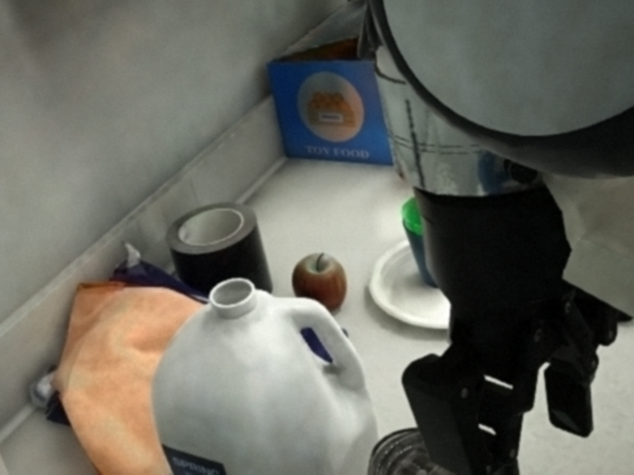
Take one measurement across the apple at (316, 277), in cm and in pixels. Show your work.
True span: about 6.6 cm
Endpoints: (294, 267), (346, 292)
Span in pixels = sqrt((346 - 294)^2 + (292 - 267)^2) = 58 px
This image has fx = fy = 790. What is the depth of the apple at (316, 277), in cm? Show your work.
Distance = focal length * true span / span in pixels = 790 * 6.6 / 58 = 89.9 cm
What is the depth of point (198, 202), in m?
1.11
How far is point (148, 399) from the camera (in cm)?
77.5
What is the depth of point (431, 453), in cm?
35.4
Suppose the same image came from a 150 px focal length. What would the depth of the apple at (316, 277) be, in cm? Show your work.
Distance = focal length * true span / span in pixels = 150 * 6.6 / 58 = 17.1 cm
